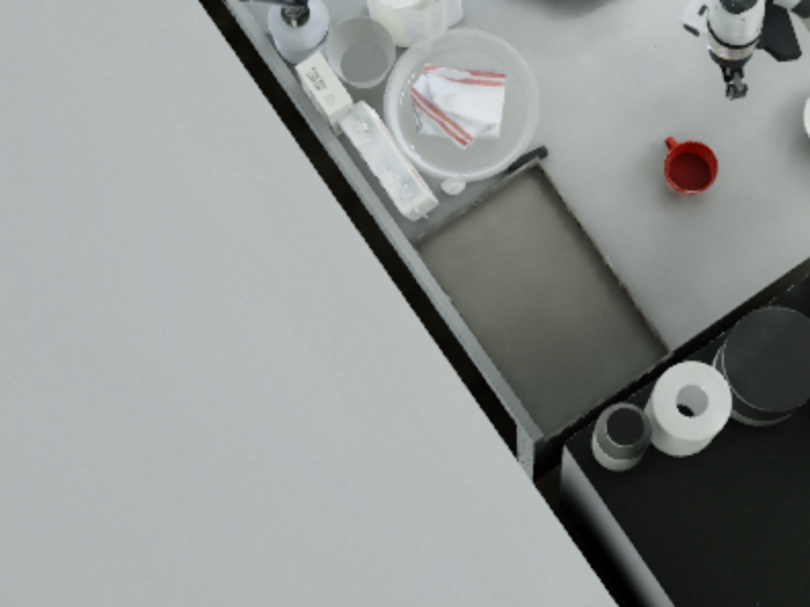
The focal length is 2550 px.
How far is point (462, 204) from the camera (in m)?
4.331
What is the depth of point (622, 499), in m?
3.435
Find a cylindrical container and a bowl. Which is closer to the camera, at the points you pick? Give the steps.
Cylindrical container: pixel (788, 372), depth ~ 321.0 cm
Bowl: pixel (487, 156), depth ~ 432.6 cm
Compare the depths: 321.0 < 432.6
Answer: cylindrical container
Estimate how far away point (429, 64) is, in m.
4.309
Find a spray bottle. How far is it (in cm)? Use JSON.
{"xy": [302, 17], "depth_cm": 417.2}
